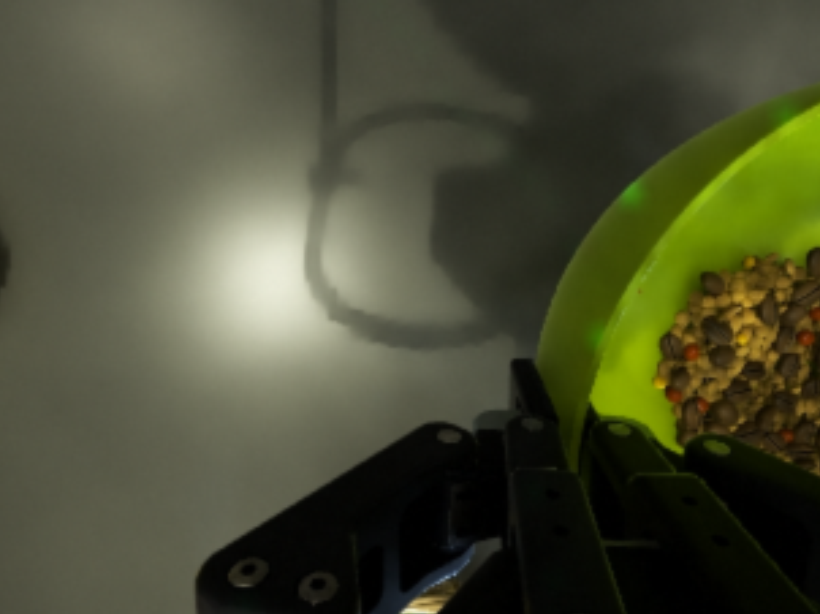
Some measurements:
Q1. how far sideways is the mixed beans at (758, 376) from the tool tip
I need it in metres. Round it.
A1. 0.10 metres to the right

